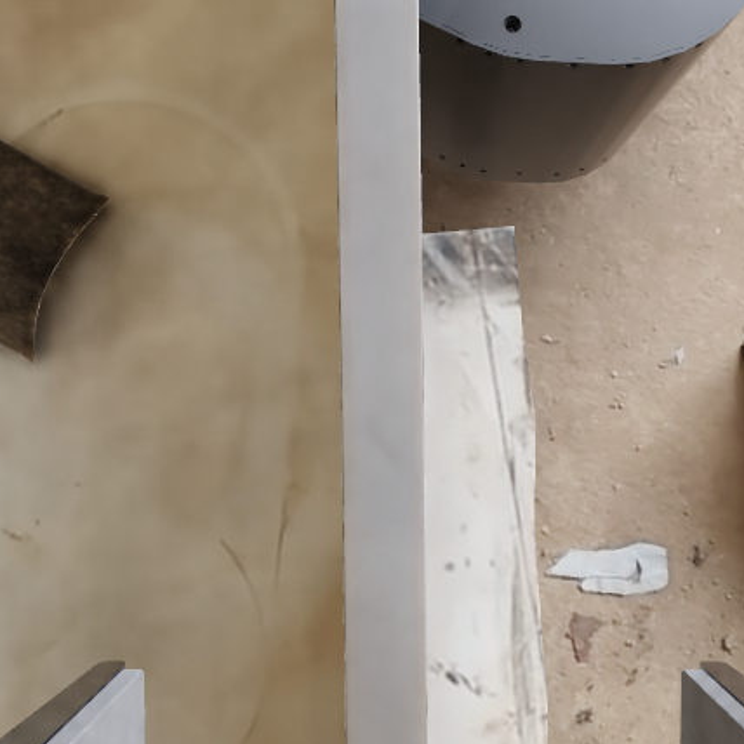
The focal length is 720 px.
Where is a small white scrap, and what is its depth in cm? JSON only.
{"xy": [649, 565], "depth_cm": 92.7}
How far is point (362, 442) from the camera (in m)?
0.155
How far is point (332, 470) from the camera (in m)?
0.373
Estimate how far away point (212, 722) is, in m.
0.377
